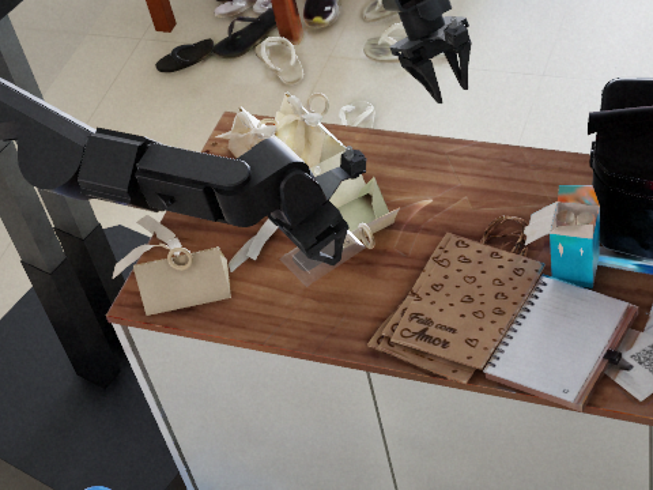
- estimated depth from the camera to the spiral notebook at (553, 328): 1.79m
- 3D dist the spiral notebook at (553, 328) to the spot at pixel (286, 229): 0.38m
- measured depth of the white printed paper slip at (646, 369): 1.73m
